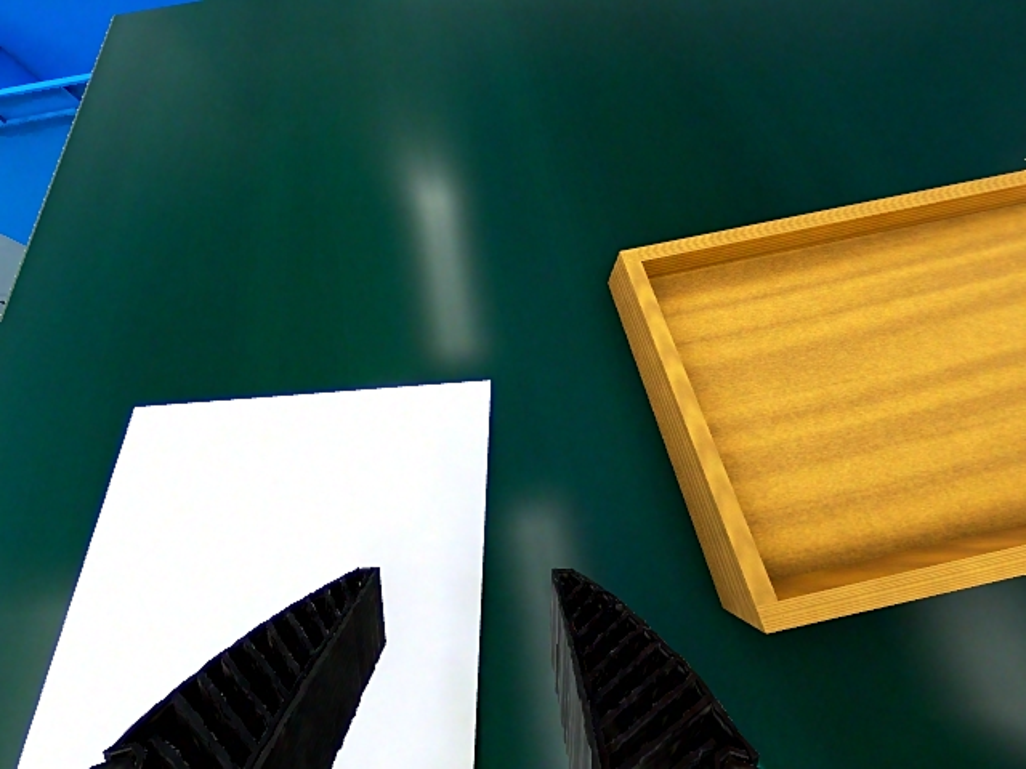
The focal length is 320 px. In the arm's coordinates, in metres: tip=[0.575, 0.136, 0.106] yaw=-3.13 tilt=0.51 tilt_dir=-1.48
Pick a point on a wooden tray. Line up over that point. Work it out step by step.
Wooden tray: pixel (1001, 561)
Going straight down, the gripper lands at: (487, 565)
Error right in the picture ≈ 0.180 m
Error up in the picture ≈ 0.007 m
Picture right, in the arm's axes = (cos(yaw), sin(yaw)) = (cos(-3.13), sin(-3.13)) = (-1.000, -0.012)
Picture up, in the arm's axes = (-sin(yaw), cos(yaw)) = (0.012, -1.000)
Move = error right * picture right + error up * picture up = 0.180 * (-1.000, -0.012) + 0.007 * (0.012, -1.000) = (-0.180, -0.009) m
Target = tip + move = (0.575, 0.136) + (-0.180, -0.009) = (0.395, 0.127) m
Length of the move = sqrt((-0.180)^2 + (-0.009)^2) = 0.180 m
Lined up before the move (within 0.02 m)? 0.180 >= 0.02, so no
